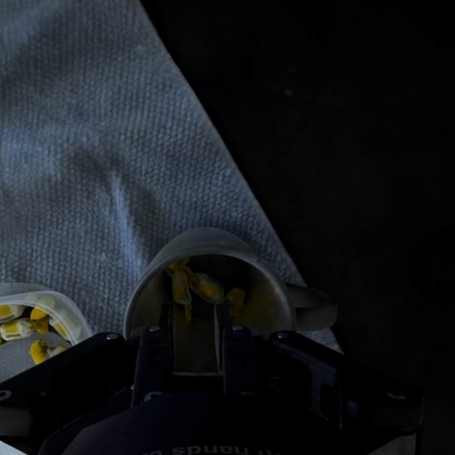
the sweet at pixel (203,290) L-R distance from jaws: right by 0.7 cm
axial distance tip to the sweet at pixel (203,290): 6.6 cm
gripper translation to pixel (163,108): left by 2.2 cm; up by 12.9 cm; forward by 9.1 cm
